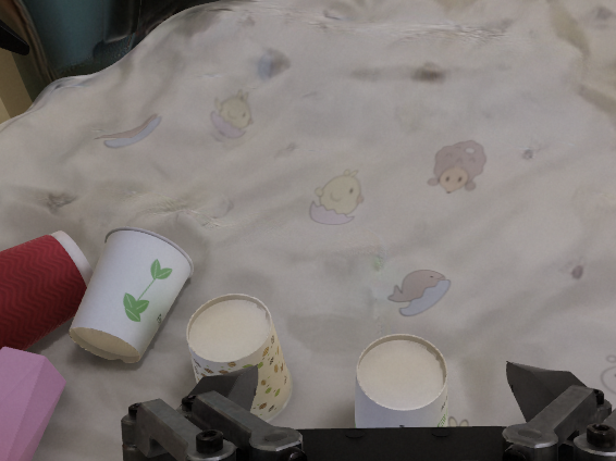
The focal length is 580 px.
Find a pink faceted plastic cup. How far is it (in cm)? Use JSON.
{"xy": [8, 401], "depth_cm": 35.4}
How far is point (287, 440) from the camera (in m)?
0.118
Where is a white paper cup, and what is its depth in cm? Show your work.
Pixel: (143, 275)
Edge pixels: (108, 359), (157, 233)
Size in the image = sqrt((157 - 108)^2 + (359 - 233)^2) = 135 px
True size ≈ 10.2 cm
Depth = focal length * true size / size in the image = 580 * 10.2 / 135 = 43.8 cm
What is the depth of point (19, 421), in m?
0.352
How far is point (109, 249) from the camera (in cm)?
43.2
